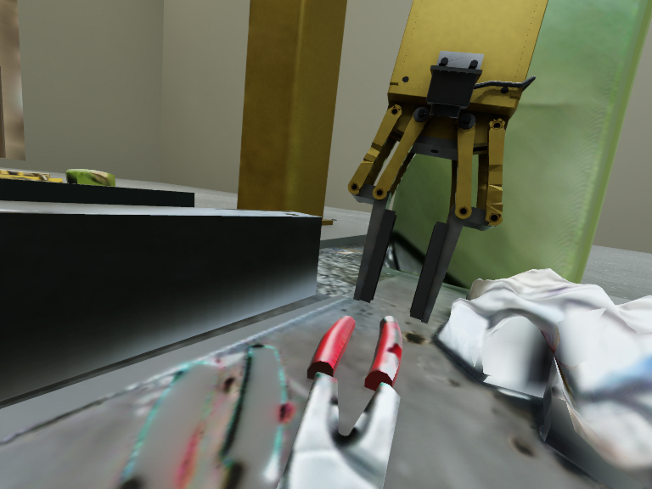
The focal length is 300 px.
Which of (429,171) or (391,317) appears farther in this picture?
(429,171)

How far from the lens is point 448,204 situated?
0.359 m

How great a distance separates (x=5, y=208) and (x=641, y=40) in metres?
0.469

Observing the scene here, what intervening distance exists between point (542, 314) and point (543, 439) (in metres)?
0.067

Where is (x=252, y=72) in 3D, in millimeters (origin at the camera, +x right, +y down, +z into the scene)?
(-158, -370, 638)

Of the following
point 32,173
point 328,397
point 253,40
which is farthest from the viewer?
point 32,173

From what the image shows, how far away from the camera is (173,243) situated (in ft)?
0.550

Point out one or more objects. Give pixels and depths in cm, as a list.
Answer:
- red handled tin snips (317, 454): 10.1 cm
- black steel channel (85, 298): 13.8 cm

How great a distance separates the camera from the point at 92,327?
0.468 ft

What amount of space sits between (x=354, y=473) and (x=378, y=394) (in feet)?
0.143

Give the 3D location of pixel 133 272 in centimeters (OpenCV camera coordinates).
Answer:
(-9.9, 1.5, 15.3)

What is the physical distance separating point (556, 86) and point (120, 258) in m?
0.392

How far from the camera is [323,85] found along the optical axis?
650mm

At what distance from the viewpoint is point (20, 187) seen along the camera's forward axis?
0.248 m

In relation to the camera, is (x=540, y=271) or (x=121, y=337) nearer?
(x=121, y=337)

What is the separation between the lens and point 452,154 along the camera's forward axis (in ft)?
0.690

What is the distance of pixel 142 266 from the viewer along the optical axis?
156 mm

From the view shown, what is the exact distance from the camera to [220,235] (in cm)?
19.2
